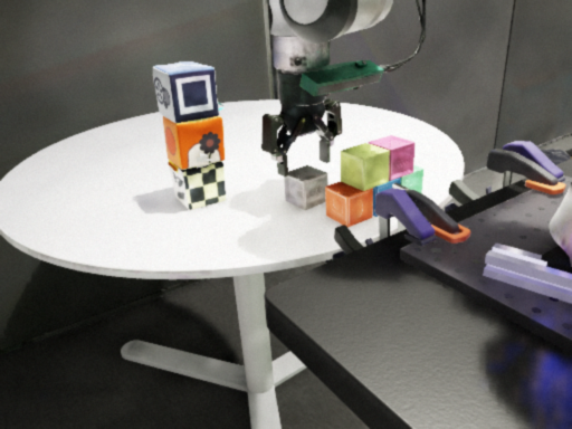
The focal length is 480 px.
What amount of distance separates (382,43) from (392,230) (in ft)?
5.023

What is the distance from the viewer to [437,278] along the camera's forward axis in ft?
1.509

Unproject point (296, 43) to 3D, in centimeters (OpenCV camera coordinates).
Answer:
(1.5, -24.3, 68.0)

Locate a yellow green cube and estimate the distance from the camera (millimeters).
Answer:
(363, 161), 711 millimeters

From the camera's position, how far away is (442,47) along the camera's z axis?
7.445 ft

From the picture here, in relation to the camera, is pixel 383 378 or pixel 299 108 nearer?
pixel 383 378

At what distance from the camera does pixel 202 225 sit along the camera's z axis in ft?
2.557

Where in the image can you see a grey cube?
[308, 192]

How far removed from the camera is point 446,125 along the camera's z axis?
8.168 feet

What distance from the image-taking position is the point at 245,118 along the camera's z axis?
1352mm

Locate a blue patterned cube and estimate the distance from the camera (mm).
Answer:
(186,82), 736 mm

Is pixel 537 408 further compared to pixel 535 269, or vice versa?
pixel 535 269

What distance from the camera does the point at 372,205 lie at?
0.757 m

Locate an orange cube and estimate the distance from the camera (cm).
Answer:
(346, 209), 72.9 cm

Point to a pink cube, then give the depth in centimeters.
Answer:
[403, 158], 76.6 centimeters

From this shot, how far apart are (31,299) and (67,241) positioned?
1.005 meters

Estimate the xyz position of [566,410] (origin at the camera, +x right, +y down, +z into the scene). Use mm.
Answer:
(186, 130, 319)

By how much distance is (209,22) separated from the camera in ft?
5.228

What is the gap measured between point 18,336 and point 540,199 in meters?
1.641

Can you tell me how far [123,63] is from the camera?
4.884 feet

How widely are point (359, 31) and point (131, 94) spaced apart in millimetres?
961

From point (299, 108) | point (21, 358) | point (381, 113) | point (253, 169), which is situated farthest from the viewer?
point (21, 358)
